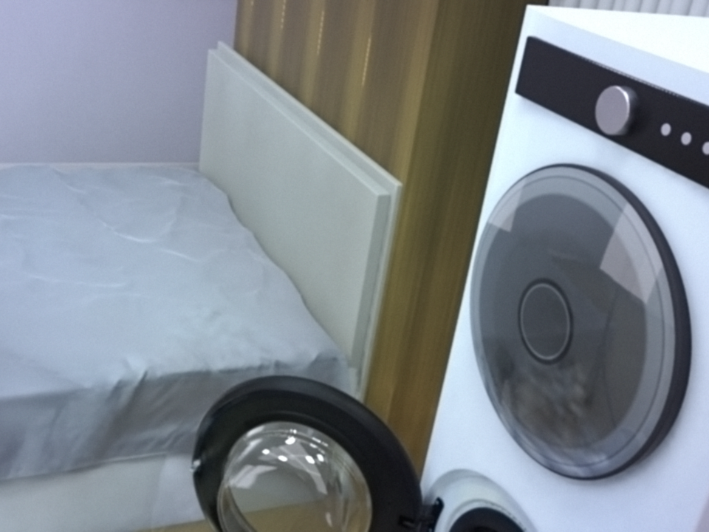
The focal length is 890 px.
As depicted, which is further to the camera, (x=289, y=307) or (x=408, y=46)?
(x=289, y=307)

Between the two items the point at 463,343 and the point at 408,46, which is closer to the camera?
the point at 463,343

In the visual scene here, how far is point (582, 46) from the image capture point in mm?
1257

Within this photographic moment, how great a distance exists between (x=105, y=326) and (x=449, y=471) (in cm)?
104.5

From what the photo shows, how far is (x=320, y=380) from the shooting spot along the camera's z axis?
2.283m

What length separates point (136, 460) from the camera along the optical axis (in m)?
2.176

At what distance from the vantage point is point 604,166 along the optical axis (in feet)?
4.033

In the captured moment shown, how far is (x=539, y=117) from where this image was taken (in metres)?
1.354

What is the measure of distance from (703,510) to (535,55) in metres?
0.673

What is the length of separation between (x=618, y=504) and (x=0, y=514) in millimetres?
1486

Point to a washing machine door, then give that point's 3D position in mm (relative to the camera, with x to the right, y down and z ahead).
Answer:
(580, 251), at (308, -20, 1234)

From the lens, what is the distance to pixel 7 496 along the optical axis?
2.065m

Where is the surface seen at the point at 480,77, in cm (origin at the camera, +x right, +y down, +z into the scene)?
(28.7, -43.1, 205.6)

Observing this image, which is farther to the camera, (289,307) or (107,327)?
(289,307)

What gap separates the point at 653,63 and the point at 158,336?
148.3 cm

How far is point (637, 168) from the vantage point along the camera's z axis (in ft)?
3.854

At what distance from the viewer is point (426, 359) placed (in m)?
2.373

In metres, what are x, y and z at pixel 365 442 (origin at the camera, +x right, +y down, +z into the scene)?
(0.020, 0.333, 1.690)
